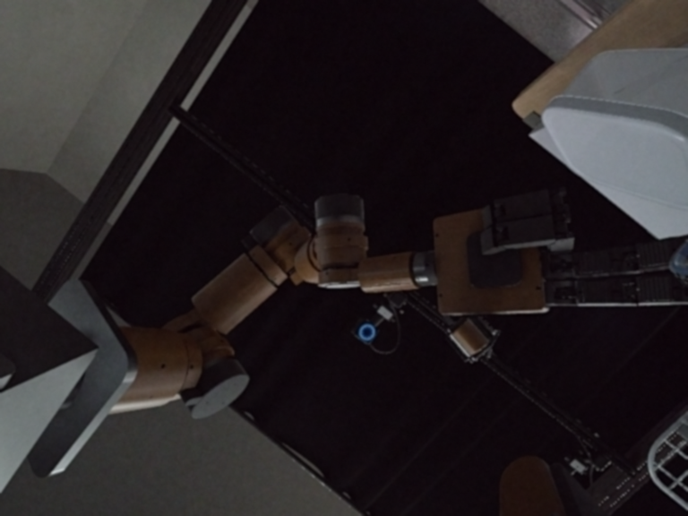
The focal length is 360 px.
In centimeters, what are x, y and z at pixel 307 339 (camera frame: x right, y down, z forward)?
(-16.0, 36.1, 157.2)

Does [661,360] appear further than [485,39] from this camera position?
Yes

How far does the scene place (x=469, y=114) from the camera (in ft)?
4.515

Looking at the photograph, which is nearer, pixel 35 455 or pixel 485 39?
pixel 35 455

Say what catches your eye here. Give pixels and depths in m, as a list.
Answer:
- white plastic container (603, 76): 0.274 m
- white wire basket (675, 425): 0.350 m

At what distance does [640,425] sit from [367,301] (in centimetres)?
119.8

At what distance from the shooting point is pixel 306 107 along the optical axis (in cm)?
144.4

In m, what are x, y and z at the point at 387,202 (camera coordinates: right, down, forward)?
(0.178, -0.225, 1.460)

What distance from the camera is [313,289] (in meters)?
1.540

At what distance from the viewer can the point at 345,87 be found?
4.708 feet

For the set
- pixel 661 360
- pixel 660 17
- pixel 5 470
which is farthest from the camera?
pixel 661 360

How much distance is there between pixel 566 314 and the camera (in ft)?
4.673

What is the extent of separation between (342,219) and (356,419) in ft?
4.297

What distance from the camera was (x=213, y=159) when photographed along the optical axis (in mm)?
1519

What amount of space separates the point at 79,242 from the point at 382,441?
4.669 feet

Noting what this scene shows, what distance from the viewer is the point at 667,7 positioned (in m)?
0.250

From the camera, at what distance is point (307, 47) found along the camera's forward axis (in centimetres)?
139.6

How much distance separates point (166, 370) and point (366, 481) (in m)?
1.368
